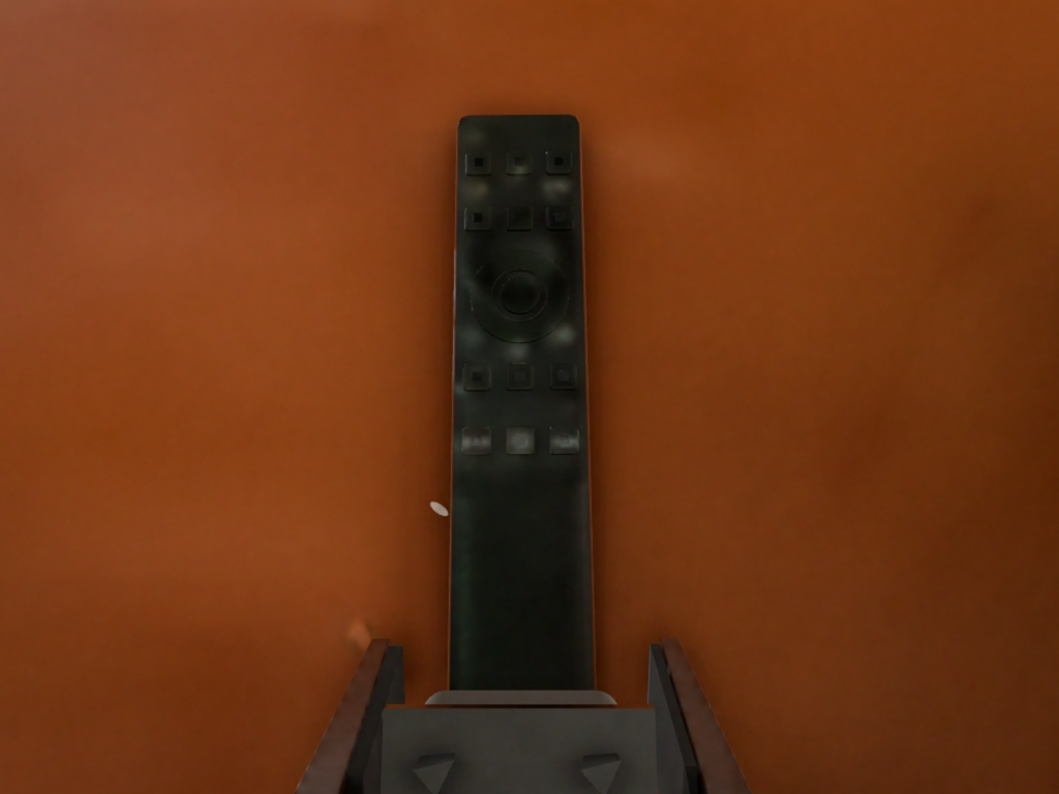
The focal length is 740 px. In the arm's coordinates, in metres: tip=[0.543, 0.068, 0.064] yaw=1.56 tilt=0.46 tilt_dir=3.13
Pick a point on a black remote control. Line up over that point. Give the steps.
Black remote control: at (523, 374)
Where the gripper would land: (525, 680)
Error right in the picture ≈ 0.000 m
Error up in the picture ≈ 0.073 m
Picture right, in the arm's axes = (cos(yaw), sin(yaw)) = (cos(1.56), sin(1.56)) = (0.011, 1.000)
Picture up, in the arm's axes = (-sin(yaw), cos(yaw)) = (-1.000, 0.011)
Move = error right · picture right + error up · picture up = 0.000 · (0.011, 1.000) + 0.073 · (-1.000, 0.011) = (-0.073, 0.001) m
Goal = tip + move = (0.543, 0.068) + (-0.073, 0.001) = (0.470, 0.069) m
Distance to move = √((-0.073)² + 0.001²) = 0.073 m
Lined up before moving (within 0.02 m)? 0.073 ≥ 0.02, so no
